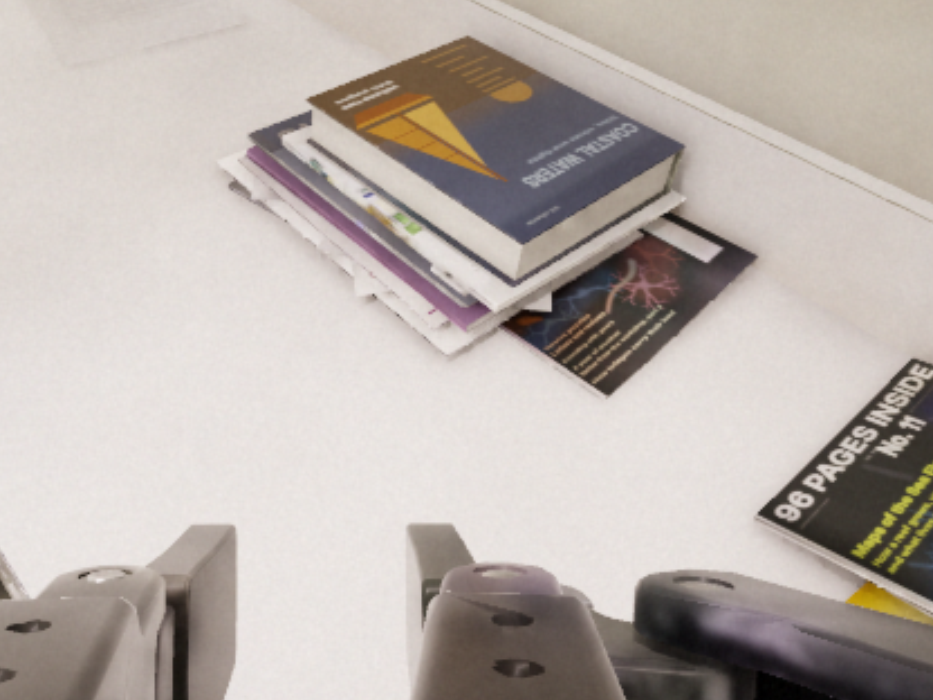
What is the projected distance from the fingertips to point x=633, y=559 along the approach direction? (Unit: metres)
=> 0.384 meters from the fingertips.
how much distance between gripper fingers and point x=633, y=548
(Unit: metres)
=> About 0.430 meters straight-line.
Compared with the jaws, is point x=633, y=559 on the left or the right?
=> That's right.
